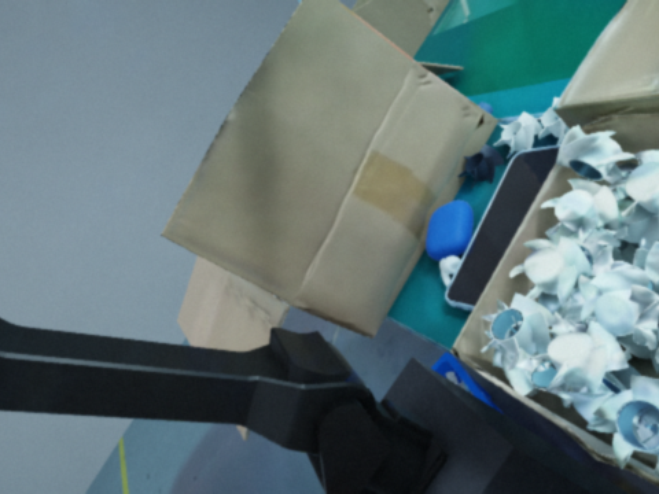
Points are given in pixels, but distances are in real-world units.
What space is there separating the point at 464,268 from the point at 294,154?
0.620 ft

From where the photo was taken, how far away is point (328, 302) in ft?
1.615

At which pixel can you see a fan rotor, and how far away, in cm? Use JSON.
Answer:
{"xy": [577, 151], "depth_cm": 31.7}

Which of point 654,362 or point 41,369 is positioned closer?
point 41,369

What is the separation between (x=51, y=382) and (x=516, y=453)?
0.301 meters

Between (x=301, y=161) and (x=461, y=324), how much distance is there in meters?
0.206

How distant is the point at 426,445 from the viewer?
15.19 inches

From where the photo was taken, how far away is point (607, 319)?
0.274m

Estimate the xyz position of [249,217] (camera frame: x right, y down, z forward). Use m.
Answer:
(-0.072, -0.026, 0.443)

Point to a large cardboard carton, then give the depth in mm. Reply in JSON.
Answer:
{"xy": [308, 214], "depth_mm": 467}

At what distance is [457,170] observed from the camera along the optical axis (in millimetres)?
545

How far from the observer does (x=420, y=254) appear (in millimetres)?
541

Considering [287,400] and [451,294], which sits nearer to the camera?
[287,400]

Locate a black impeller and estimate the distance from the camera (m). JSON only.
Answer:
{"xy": [482, 165], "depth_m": 0.513}

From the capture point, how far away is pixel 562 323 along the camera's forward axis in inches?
12.06

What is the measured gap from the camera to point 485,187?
520mm

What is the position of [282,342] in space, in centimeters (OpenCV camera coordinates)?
(-3.3, 6.6, 34.1)

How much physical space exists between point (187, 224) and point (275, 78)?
150mm

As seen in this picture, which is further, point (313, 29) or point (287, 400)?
point (313, 29)

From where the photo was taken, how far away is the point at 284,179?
0.453 m
